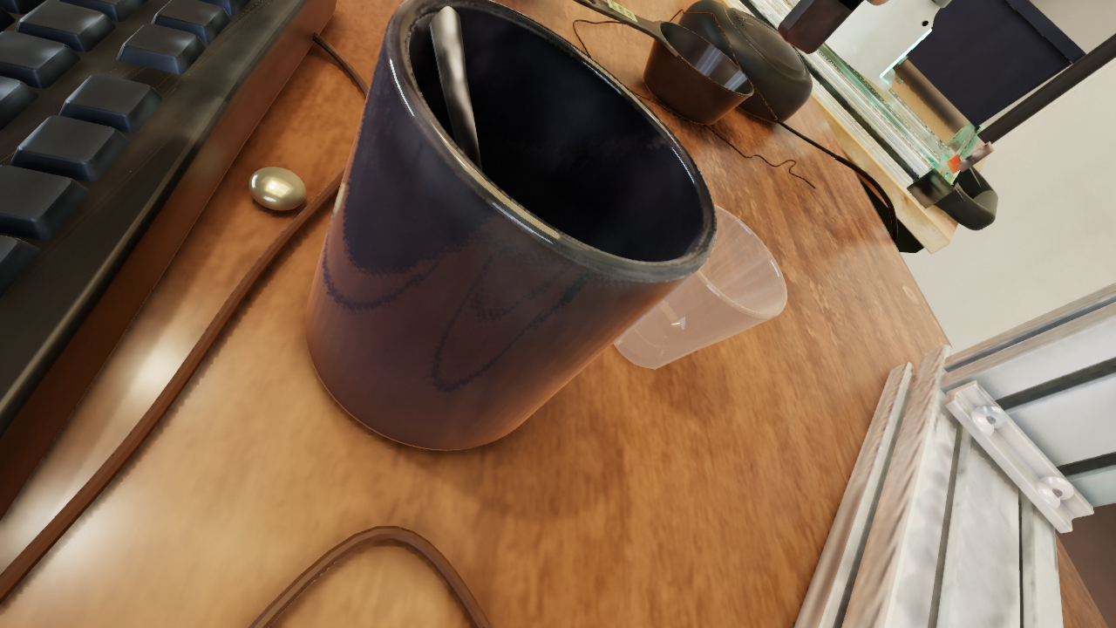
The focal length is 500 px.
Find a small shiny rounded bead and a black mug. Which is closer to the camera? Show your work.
Small shiny rounded bead: pixel (276, 196), depth ≈ 16.6 cm
Black mug: pixel (463, 335), depth ≈ 10.4 cm
Depths: 10.4 < 16.6
Answer: black mug
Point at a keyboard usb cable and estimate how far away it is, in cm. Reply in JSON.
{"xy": [111, 465], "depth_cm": 11.1}
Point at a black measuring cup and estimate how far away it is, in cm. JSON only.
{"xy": [691, 68], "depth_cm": 34.9}
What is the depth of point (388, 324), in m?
0.11
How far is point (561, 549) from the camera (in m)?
0.16
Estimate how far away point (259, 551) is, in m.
0.12
